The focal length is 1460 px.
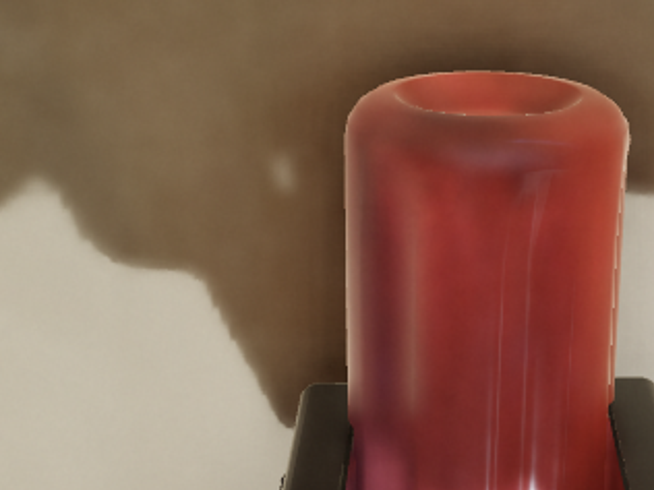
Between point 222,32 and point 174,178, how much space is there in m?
0.019

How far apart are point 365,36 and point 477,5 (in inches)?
0.55

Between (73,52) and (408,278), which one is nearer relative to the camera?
(408,278)

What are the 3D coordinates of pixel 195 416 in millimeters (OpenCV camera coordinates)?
(-17, 22, 191)

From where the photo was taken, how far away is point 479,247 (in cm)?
14.3

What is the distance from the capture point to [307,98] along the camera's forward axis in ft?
0.583

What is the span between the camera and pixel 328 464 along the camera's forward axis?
0.154 meters

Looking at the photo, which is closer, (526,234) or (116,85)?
(526,234)

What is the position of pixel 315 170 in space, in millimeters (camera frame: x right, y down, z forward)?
(-1, -9, 180)

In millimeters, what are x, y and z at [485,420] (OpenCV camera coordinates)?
(16, 18, 149)

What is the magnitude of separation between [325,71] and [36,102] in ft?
0.116

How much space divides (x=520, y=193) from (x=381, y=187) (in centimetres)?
1.5

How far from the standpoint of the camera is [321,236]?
0.183m

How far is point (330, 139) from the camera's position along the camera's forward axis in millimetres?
179

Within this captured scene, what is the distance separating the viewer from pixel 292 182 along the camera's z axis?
18.1cm

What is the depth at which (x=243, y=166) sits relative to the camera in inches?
7.12

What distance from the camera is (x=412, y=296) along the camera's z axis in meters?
0.149

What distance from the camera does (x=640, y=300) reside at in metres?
0.183

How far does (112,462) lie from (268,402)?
0.022 meters

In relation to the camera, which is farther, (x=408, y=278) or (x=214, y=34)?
(x=214, y=34)
